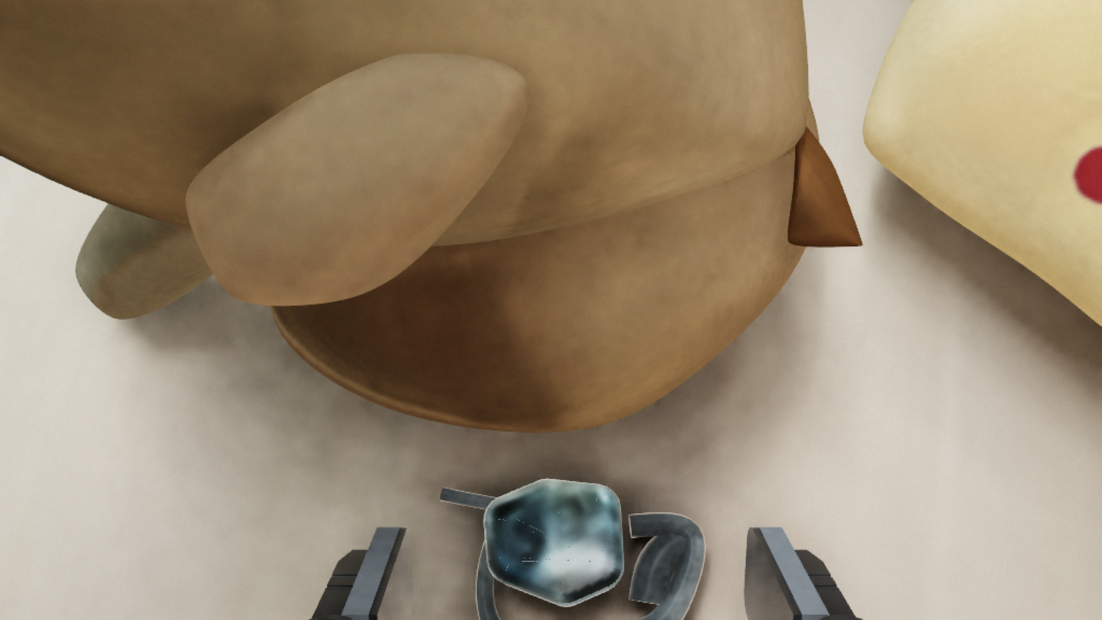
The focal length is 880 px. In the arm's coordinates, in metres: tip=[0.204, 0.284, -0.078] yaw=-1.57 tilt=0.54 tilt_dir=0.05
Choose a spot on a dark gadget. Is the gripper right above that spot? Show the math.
Dark gadget: at (565, 554)
Going straight down, the gripper lands at: (578, 559)
Offset right in the picture ≈ -0.003 m
Offset up in the picture ≈ 0.001 m
Picture right, in the arm's axes = (cos(yaw), sin(yaw)) = (cos(-1.57), sin(-1.57)) = (0.001, -1.000)
Picture up, in the arm's axes = (-sin(yaw), cos(yaw)) = (1.000, 0.001)
Move = offset right × picture right + offset up × picture up = -0.003 × (0.001, -1.000) + 0.001 × (1.000, 0.001) = (0.001, 0.003) m
New position = tip + move = (0.204, 0.284) + (0.001, 0.003) = (0.205, 0.287) m
Distance to move = √(0.001² + 0.003²) = 0.003 m
Lined up (within 0.02 m)? 0.003 < 0.02, so yes
